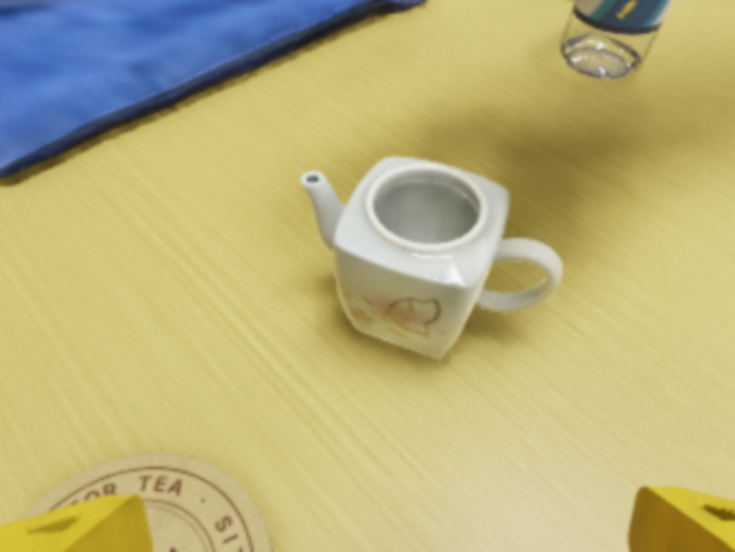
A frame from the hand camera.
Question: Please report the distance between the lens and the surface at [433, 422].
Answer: 22.9 centimetres

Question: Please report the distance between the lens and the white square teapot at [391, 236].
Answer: 20.2 centimetres

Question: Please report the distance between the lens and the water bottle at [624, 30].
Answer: 37.6 centimetres

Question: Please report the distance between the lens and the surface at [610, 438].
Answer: 22.6 centimetres

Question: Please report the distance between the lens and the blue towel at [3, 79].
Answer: 36.0 centimetres

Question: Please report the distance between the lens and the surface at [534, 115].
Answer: 37.9 centimetres

